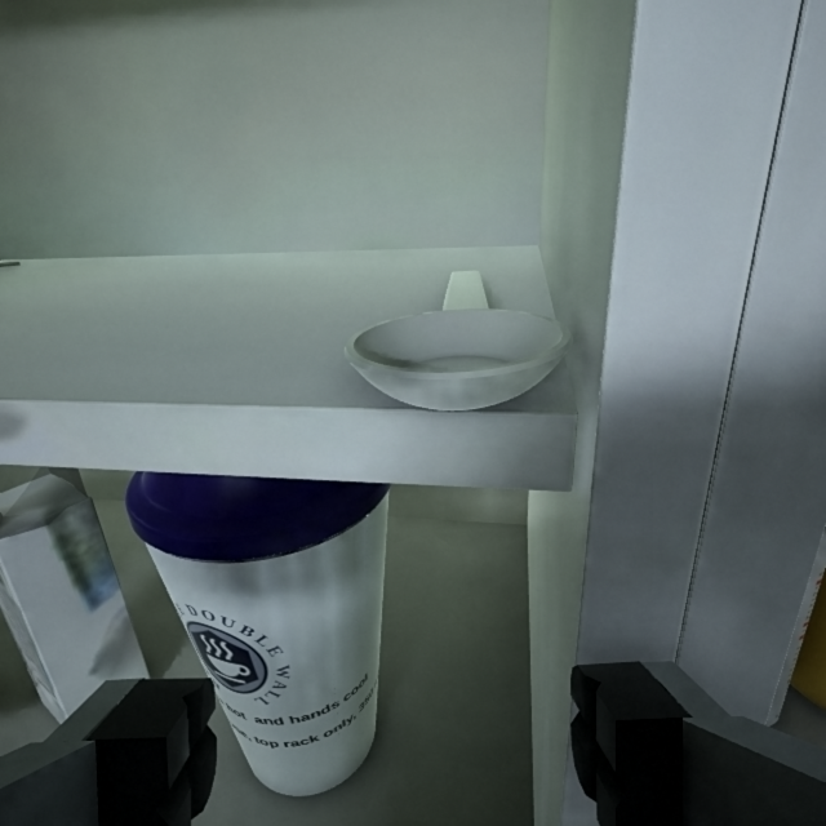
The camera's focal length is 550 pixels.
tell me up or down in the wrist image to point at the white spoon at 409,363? Up
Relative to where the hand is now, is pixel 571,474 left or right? Right
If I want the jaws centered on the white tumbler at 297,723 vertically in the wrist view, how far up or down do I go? Down by 2.9 inches
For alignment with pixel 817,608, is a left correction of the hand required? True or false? False
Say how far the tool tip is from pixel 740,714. 2.6 inches
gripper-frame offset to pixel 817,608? Right by 7.4 inches / down by 1.8 inches / forward by 6.0 inches
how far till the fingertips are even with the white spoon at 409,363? 1.7 inches
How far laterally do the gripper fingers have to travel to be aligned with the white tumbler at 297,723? Left by 1.4 inches
